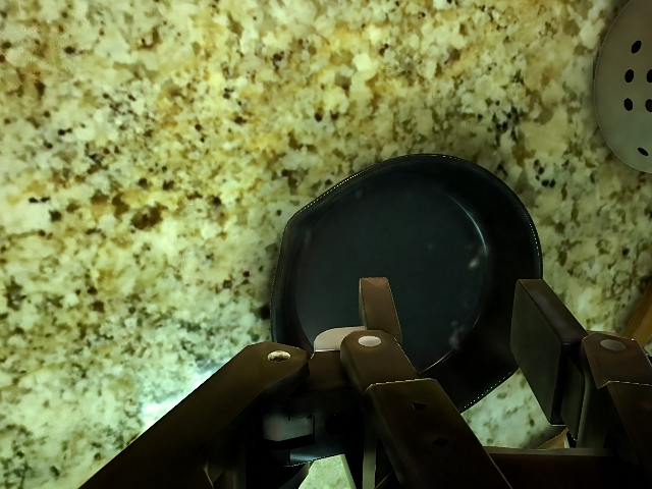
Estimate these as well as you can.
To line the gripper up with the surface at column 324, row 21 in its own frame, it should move 38 mm to the left and 80 mm up.
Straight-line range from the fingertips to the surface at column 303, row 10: 193 mm.
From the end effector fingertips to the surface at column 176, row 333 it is 191 mm.
